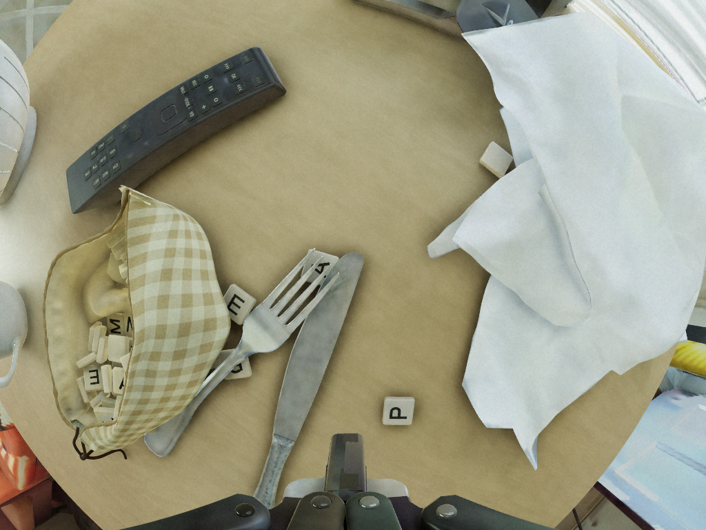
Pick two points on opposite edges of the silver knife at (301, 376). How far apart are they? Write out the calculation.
Actual size ≈ 2.2 cm
Opposite edges: (285, 370), (320, 383)
Apparent size = √((320 − 285)² + (383 − 370)²) = 37 px
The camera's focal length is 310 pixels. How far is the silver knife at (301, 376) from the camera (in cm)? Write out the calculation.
Distance = focal length × actual size ÷ apparent size = 310 × 2.2 ÷ 37 = 18.4 cm
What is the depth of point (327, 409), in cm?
17.9
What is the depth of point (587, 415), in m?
0.179
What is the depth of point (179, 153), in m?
0.180
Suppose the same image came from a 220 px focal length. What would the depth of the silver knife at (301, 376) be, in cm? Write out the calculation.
Distance = focal length × actual size ÷ apparent size = 220 × 2.2 ÷ 37 = 13.1 cm
